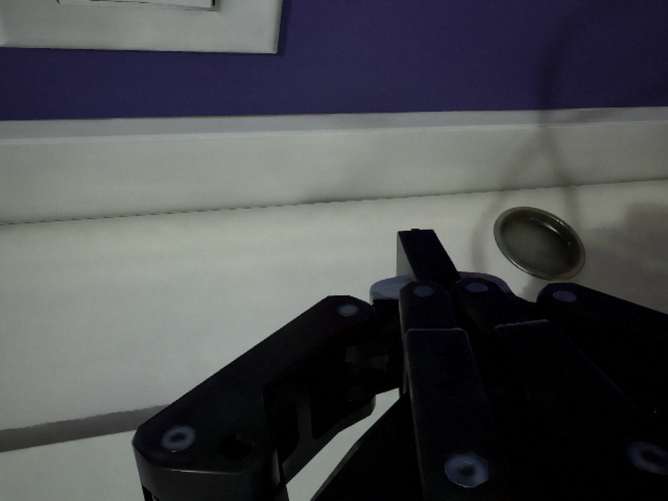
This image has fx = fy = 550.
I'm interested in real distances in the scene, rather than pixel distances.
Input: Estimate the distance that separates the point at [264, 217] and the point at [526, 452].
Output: 26.7 centimetres.
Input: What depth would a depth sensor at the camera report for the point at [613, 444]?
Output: 7.8 centimetres.
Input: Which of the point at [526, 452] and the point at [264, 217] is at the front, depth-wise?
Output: The point at [526, 452].
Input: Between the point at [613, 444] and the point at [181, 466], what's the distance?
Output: 6.3 centimetres.
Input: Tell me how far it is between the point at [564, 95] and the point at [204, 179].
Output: 23.3 centimetres.
